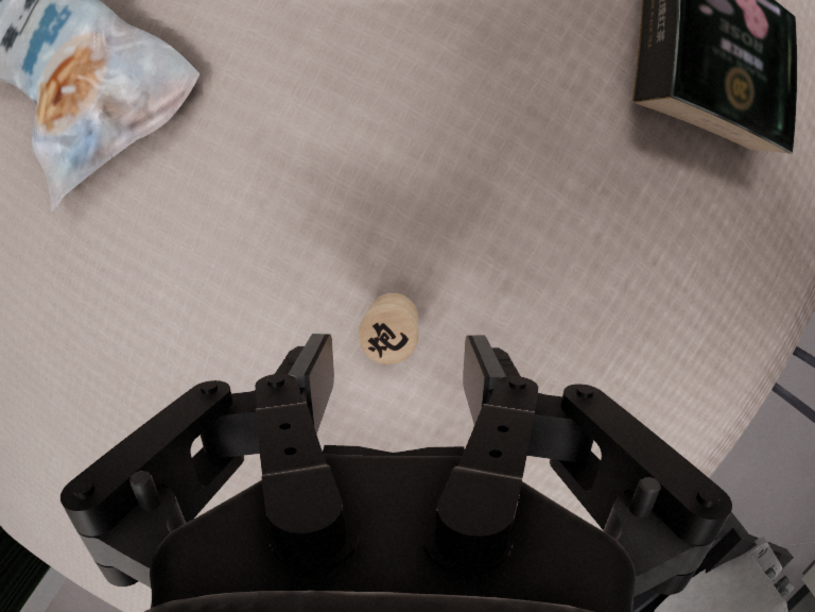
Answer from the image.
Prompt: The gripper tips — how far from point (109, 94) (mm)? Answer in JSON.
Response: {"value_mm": 185}

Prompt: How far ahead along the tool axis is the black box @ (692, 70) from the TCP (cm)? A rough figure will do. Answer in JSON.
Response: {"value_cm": 2}

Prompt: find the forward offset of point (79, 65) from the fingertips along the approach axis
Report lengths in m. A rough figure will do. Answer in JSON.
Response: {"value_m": 0.02}

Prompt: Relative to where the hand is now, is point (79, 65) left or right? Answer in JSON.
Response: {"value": "left"}

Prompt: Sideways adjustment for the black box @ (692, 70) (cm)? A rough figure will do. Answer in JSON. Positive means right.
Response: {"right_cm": 13}

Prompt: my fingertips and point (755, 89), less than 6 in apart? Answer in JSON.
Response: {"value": false}

